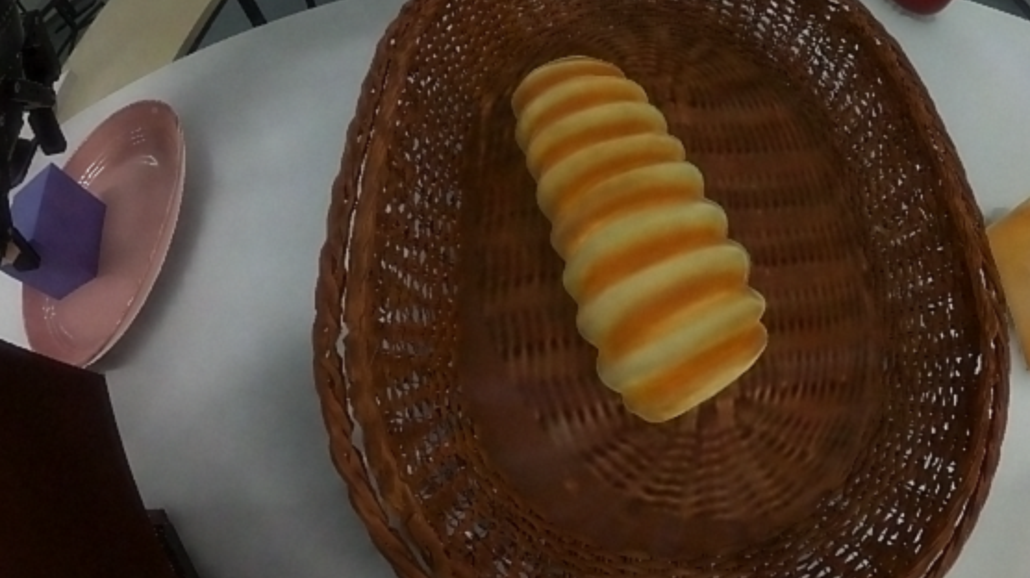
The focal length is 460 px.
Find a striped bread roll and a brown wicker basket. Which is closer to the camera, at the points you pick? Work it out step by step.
Striped bread roll: at (614, 191), depth: about 15.4 cm
Brown wicker basket: at (732, 97), depth: about 23.5 cm
Comparison: 15.4 < 23.5
Closer: striped bread roll
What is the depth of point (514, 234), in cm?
19.9
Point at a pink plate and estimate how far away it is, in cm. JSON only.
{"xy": [152, 149], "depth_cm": 22.6}
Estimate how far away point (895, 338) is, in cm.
17.2
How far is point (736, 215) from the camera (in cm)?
20.4
